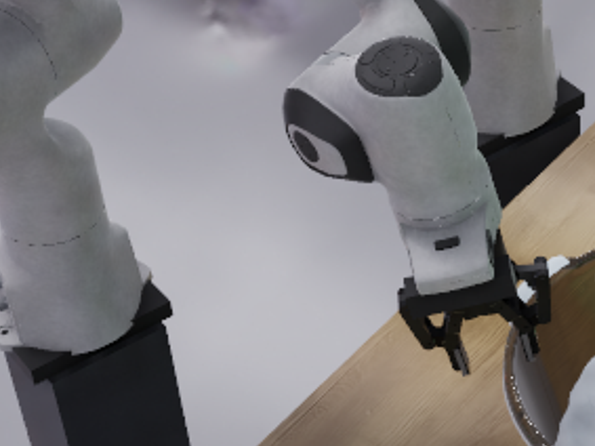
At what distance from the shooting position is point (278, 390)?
9.650 ft

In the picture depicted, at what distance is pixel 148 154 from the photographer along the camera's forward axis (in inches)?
135.81

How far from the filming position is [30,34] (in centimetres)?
177.7

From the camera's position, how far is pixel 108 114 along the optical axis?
3.558m

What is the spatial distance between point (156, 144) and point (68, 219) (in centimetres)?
158.7

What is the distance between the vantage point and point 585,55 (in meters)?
3.564

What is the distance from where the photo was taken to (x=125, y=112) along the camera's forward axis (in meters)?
3.558

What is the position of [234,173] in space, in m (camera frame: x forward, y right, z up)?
(3.382, -0.114, 0.089)

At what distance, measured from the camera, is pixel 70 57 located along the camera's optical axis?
1.806 metres

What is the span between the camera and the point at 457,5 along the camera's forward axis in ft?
6.967

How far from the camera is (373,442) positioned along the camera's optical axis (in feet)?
6.091

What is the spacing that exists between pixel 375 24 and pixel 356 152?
12.6cm

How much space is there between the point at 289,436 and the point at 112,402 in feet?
0.830

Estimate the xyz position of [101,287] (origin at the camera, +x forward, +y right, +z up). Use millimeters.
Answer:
(1961, -205, -67)

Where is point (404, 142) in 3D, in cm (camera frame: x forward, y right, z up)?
(147.2, 8.5, 6.4)

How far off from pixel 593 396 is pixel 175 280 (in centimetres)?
145.5

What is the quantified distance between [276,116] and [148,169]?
0.268 meters
